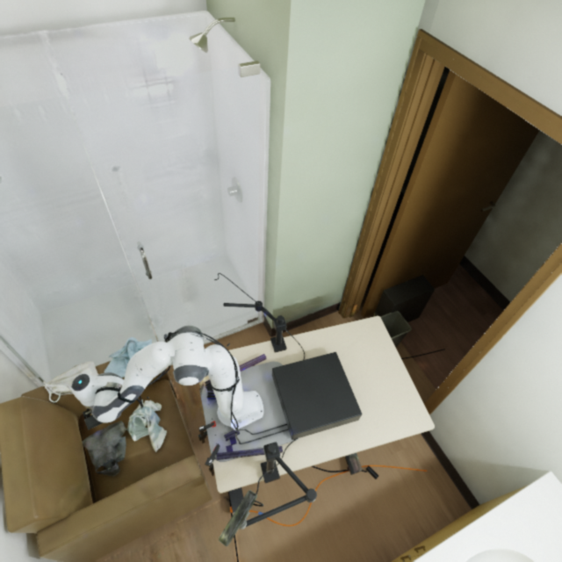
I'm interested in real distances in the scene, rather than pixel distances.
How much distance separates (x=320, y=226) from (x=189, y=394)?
1.48 metres

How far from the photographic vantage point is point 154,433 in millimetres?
2161

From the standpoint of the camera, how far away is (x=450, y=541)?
1637mm

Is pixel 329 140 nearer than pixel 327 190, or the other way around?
pixel 329 140

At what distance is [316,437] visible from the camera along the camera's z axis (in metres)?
1.98

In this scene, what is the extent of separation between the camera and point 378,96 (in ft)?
6.17

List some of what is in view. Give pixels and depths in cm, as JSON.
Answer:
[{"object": "small beige drawstring bag", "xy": [54, 385], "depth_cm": 207.5}, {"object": "dark gray cloth", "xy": [104, 443], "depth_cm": 207.2}]

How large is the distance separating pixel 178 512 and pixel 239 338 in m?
1.26

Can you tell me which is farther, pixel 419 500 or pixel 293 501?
pixel 419 500

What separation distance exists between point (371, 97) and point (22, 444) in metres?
2.19

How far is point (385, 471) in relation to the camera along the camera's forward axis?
260.1 centimetres

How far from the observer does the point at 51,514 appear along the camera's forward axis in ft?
5.55

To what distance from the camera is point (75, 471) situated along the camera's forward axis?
1.92 m

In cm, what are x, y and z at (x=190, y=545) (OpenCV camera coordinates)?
(-51.4, 149.8, 230.9)

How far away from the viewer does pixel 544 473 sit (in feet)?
6.12

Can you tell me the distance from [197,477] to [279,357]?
27.83 inches

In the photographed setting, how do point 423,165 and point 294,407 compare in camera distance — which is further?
point 423,165

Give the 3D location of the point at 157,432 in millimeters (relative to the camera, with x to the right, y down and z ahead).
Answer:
(-658, 808, 2176)
